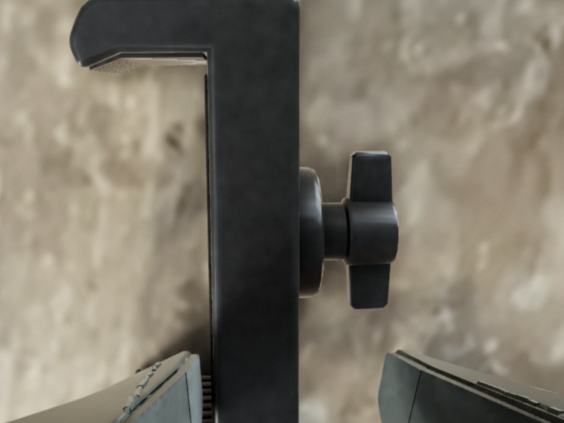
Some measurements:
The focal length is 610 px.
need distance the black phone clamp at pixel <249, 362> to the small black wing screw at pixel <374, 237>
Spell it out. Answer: Three centimetres
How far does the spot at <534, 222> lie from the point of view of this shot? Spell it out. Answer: Thirteen centimetres
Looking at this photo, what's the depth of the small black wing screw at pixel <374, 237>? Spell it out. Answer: Ten centimetres
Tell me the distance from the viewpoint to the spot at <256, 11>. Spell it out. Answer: Eight centimetres
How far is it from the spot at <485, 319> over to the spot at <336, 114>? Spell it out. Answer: Five centimetres
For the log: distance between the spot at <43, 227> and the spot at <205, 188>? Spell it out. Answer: Three centimetres
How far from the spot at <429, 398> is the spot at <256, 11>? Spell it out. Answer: Six centimetres
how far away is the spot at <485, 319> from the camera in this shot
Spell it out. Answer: Thirteen centimetres
